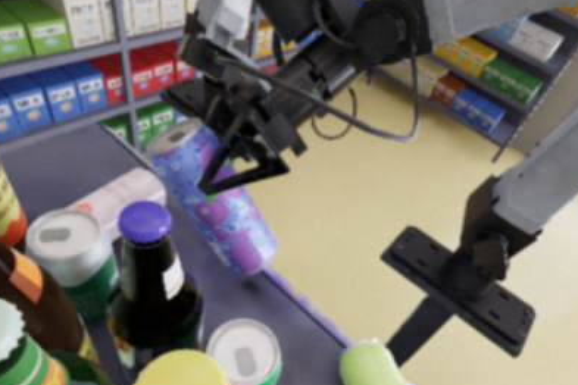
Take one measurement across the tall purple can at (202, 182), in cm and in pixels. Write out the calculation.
Actual size ≈ 17.2 cm
Endpoints: (169, 126), (255, 272)
Apparent size = √((255 - 169)² + (272 - 126)²) = 169 px
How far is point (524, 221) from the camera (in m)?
0.405
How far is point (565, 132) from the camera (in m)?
0.358
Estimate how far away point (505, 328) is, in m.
0.498
